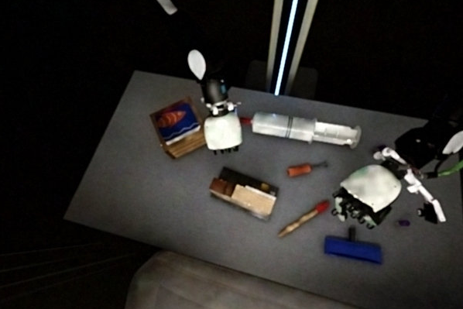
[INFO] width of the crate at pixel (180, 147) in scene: 5.9 in
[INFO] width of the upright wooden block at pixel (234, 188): 4.2 in
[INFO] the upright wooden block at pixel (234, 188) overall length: 6.5 in
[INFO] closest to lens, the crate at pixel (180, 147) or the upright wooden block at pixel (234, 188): the upright wooden block
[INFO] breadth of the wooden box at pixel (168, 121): 4.9 in
